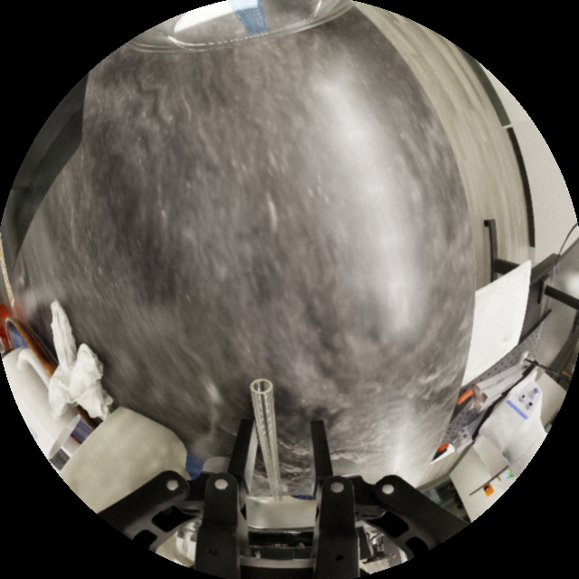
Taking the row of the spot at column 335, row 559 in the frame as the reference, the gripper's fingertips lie above it.
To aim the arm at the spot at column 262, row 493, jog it 2.7 cm to the left and 16.3 cm down.
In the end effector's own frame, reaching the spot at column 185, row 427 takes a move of 6.9 cm to the left, 1.9 cm down and 1.0 cm forward.
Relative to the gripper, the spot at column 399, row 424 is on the right.
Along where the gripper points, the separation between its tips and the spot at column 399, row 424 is 1.2 cm.
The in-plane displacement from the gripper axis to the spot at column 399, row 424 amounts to 8.1 cm to the right and 1.9 cm down.
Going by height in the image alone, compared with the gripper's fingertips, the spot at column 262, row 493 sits lower.
